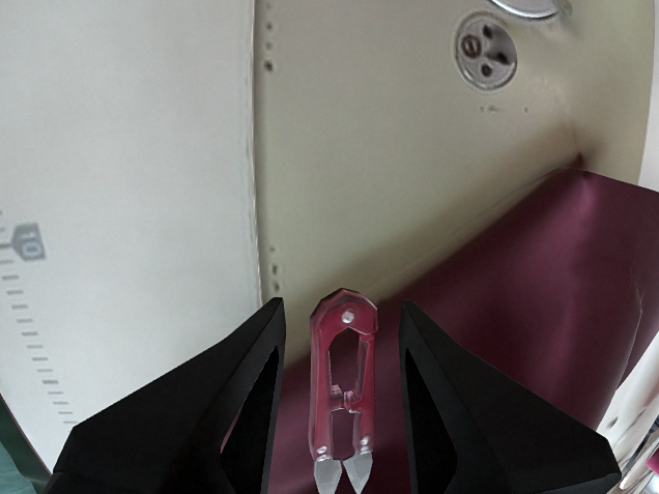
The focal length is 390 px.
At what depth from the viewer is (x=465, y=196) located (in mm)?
120

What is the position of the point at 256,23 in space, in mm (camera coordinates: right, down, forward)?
(-19, -56, 86)

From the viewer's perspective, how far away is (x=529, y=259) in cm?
12.8

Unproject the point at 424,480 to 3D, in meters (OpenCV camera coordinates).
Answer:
(0.023, 0.058, 0.083)

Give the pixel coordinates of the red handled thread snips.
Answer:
(347, 304)

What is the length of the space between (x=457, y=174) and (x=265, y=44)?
7.0 centimetres

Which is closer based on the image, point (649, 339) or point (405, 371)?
point (405, 371)

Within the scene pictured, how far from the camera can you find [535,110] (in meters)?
0.115

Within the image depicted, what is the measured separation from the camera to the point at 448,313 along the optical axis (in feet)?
0.413

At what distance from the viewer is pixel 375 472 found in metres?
0.151

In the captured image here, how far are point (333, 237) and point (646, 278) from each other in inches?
7.16

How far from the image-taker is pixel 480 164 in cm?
11.7

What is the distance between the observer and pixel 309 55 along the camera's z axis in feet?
0.302

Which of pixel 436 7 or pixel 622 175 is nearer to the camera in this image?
pixel 436 7

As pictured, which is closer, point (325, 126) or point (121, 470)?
point (121, 470)

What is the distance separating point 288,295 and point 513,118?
0.094 m

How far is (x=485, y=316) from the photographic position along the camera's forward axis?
0.132 metres

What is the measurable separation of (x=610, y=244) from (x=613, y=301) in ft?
0.087
